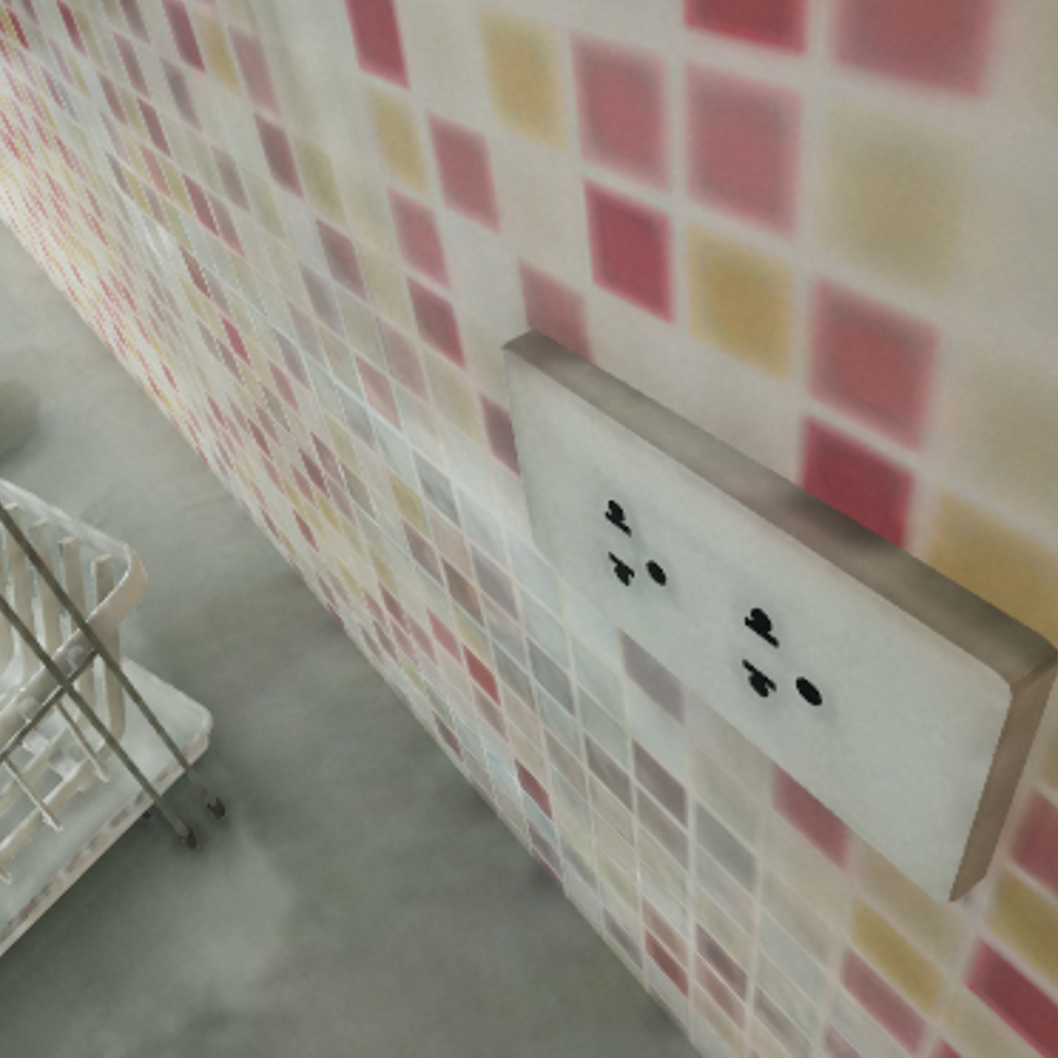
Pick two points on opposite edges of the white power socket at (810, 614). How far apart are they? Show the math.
Real span ≈ 12.1 cm
Edges: (500, 349), (1015, 790)
Apparent span = √((1015 - 500)² + (790 - 349)²) = 678 px
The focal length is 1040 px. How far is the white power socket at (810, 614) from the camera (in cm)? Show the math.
Depth = focal length × real span / apparent span = 1040 × 12.1 / 678 = 18.6 cm
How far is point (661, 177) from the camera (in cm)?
16.5
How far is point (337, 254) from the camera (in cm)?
30.2
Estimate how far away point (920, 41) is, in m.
0.116
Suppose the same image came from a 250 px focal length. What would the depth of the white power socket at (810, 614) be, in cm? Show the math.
Depth = focal length × real span / apparent span = 250 × 12.1 / 678 = 4.5 cm
